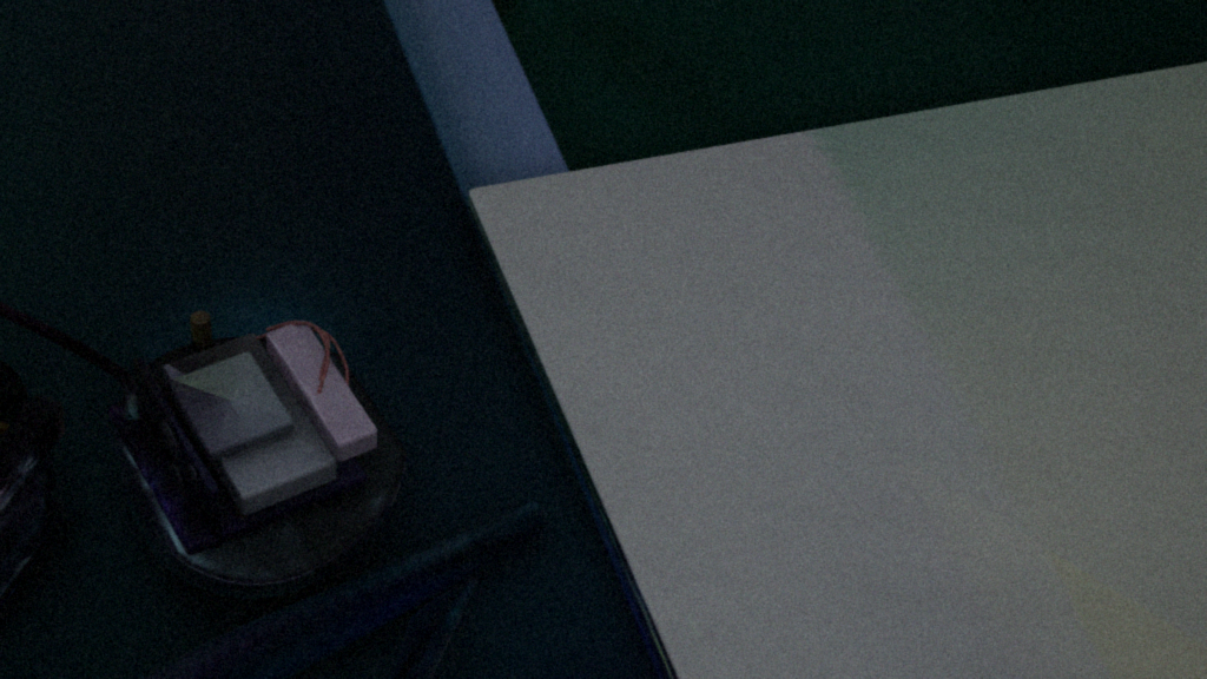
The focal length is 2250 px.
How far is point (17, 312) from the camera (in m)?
0.726
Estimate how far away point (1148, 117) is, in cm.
87.5
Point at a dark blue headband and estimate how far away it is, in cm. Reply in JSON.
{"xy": [413, 573], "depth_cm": 68.6}
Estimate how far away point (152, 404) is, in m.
0.674
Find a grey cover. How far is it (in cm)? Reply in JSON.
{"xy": [211, 498], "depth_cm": 64.9}
